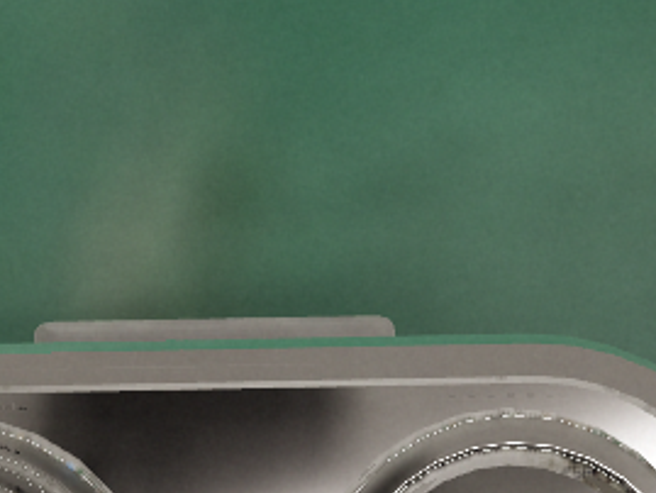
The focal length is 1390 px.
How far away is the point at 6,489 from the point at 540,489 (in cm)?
3.4

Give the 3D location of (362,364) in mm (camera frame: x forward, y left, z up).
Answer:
(89, -2, -8)

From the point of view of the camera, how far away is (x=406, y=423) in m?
0.089

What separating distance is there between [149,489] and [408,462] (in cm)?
1.6

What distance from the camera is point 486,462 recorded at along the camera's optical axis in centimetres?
8.9

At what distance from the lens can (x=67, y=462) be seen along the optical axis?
0.085 m

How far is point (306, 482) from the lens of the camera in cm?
8.8

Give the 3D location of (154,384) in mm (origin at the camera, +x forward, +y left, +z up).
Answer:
(87, 11, -9)

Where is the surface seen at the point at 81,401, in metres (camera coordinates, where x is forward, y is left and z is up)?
(0.087, 0.016, -0.010)

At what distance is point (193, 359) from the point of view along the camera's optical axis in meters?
0.088

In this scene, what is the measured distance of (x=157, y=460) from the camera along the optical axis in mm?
87

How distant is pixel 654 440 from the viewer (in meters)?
0.090

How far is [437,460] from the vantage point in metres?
0.088

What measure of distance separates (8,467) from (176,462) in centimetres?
1.1

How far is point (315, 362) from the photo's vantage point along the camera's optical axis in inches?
3.48
